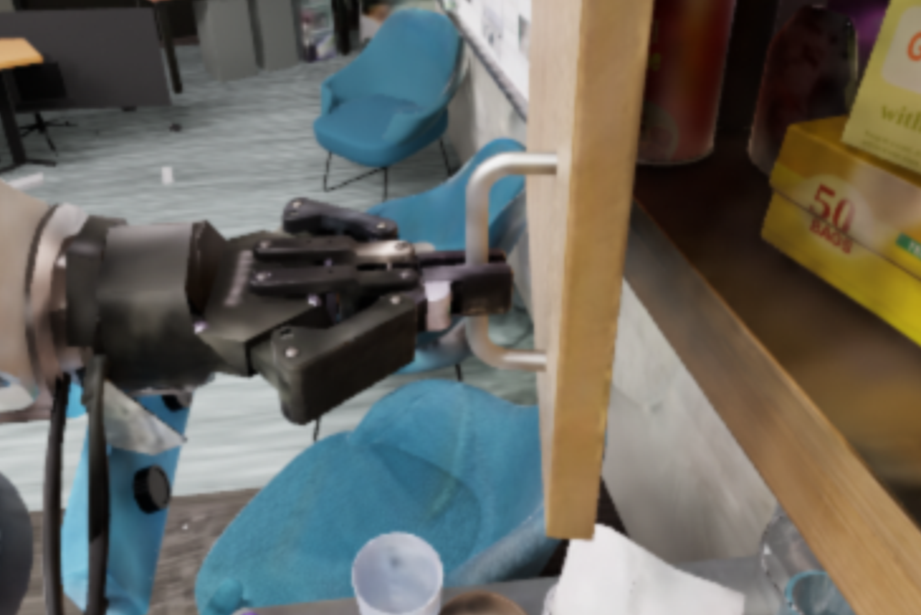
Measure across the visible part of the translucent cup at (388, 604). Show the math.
Physical span ≈ 7.7 cm
Endpoints: (359, 604), (439, 604)
Apparent span = 439 - 359 = 80 px
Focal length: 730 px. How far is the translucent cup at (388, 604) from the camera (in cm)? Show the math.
Distance from the camera = focal length · physical span / apparent span = 730 · 7.7 / 80 = 70.3 cm
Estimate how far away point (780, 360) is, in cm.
30.5
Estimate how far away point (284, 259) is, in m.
0.307
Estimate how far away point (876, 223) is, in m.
0.304
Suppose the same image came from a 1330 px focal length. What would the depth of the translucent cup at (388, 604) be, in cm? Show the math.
Distance from the camera = focal length · physical span / apparent span = 1330 · 7.7 / 80 = 128.0 cm
